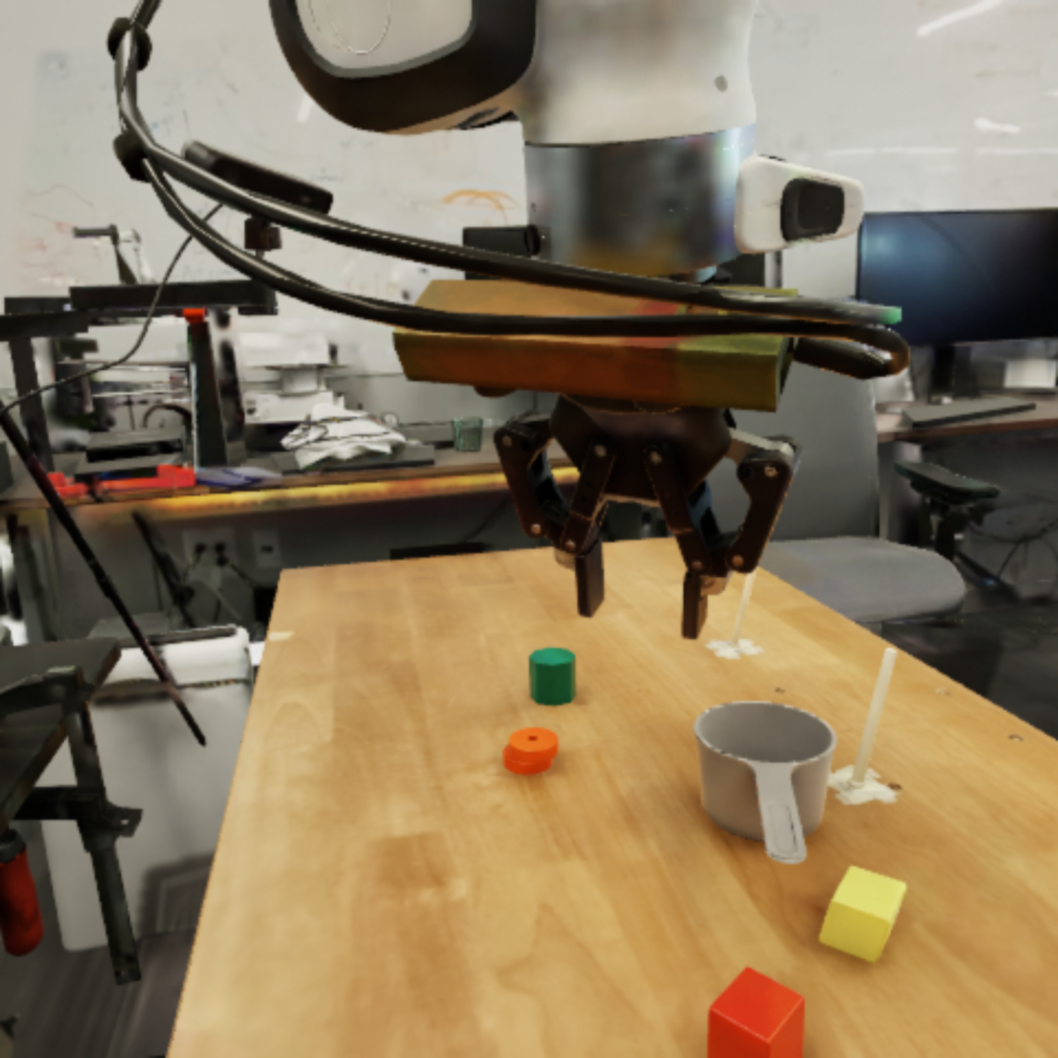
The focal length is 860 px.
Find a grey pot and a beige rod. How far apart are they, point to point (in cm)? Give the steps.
Grey pot: at (750, 743), depth ≈ 58.7 cm
Beige rod: at (876, 704), depth ≈ 57.0 cm
Offset in the image plane ≈ 8.4 cm
Depth offset = 58.7 - 57.0 = 1.7 cm
Distance = √(offset in the image plane² + depth offset²) = √(8.4² + 1.7²) = 8.6 cm
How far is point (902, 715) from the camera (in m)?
0.68
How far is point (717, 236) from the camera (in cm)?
31.4
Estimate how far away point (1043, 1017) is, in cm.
39.1
